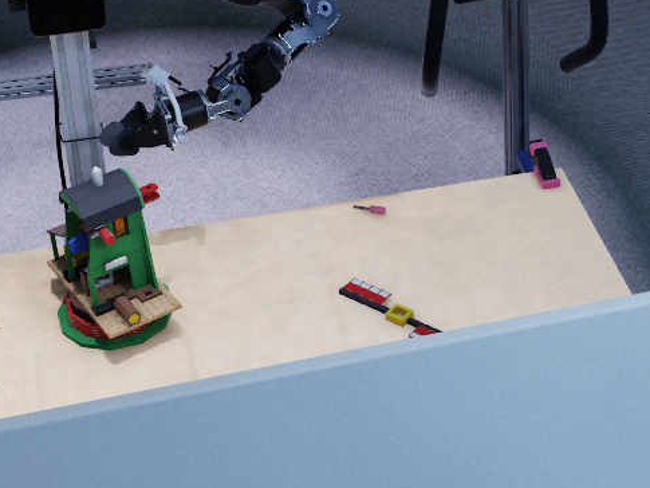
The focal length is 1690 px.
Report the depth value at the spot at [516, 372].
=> Approximately 1.79 m.
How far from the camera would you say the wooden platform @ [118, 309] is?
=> Approximately 2.43 m.
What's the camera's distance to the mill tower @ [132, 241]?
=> Approximately 2.43 m.
